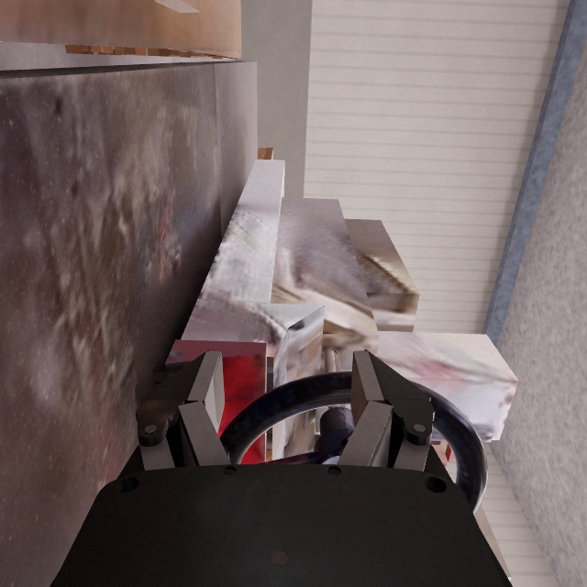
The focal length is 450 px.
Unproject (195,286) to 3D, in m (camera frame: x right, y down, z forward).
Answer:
(-0.144, -0.010, 0.662)

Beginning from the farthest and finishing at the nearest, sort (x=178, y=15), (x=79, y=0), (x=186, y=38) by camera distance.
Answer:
(x=186, y=38) → (x=178, y=15) → (x=79, y=0)

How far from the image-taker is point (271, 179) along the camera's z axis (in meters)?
1.03

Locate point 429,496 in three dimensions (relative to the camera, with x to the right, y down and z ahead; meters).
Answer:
(0.029, 0.044, 0.096)

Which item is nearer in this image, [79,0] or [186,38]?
[79,0]

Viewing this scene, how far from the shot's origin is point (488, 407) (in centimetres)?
56.6

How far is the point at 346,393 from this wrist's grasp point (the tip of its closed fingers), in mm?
130

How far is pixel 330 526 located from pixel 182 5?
1.470 ft

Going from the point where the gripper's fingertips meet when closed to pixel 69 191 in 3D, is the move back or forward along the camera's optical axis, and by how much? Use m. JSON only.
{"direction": "forward", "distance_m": 0.082}

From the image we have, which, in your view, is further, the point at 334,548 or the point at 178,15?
the point at 178,15

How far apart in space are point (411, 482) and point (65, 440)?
0.26 metres

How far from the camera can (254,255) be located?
0.63m

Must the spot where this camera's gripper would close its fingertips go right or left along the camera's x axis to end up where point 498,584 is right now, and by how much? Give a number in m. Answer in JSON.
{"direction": "right", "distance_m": 0.038}

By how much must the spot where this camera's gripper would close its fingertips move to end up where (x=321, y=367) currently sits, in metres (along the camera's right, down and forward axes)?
(0.037, 0.056, 0.358)

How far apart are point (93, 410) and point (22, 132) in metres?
0.19

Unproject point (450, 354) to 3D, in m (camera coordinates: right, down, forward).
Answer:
(0.207, 0.080, 0.592)

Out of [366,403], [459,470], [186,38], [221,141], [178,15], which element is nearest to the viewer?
[366,403]

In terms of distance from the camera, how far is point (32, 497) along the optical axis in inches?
9.77

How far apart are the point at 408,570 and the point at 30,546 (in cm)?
25.2

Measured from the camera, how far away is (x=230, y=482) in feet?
0.33

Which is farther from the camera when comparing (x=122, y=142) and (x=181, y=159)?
(x=181, y=159)

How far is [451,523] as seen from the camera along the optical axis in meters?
0.09

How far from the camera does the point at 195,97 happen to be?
620 mm

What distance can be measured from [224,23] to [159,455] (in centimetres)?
94.6

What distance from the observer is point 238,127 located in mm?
1091

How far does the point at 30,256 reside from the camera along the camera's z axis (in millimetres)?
239

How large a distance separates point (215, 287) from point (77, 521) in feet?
0.94
